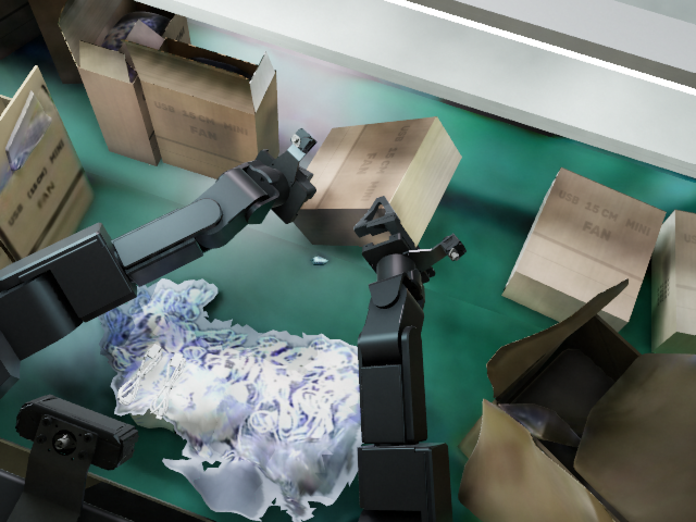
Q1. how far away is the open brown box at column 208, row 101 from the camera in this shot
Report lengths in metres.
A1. 1.195 m

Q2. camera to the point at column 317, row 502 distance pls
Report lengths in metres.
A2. 1.149 m

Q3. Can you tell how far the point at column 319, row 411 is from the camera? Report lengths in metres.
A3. 1.100 m

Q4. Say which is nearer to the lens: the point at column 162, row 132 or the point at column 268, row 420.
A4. The point at column 268, row 420

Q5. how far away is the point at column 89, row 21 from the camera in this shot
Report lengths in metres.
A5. 1.202 m

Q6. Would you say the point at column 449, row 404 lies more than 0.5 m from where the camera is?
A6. Yes

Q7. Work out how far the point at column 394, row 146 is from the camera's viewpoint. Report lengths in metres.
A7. 1.229 m

